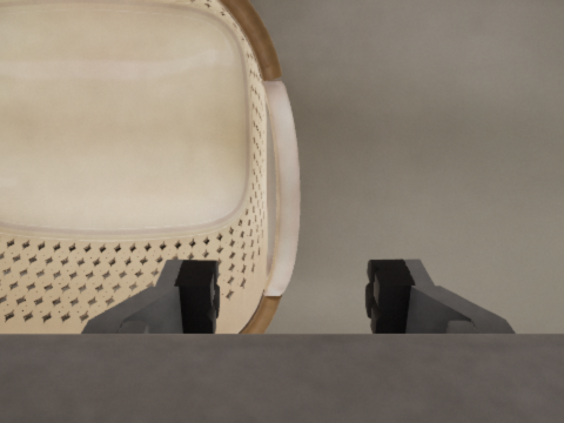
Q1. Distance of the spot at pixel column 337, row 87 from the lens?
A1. 372 mm

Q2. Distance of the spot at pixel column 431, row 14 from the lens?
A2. 353 mm

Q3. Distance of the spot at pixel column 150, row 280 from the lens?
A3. 365 mm

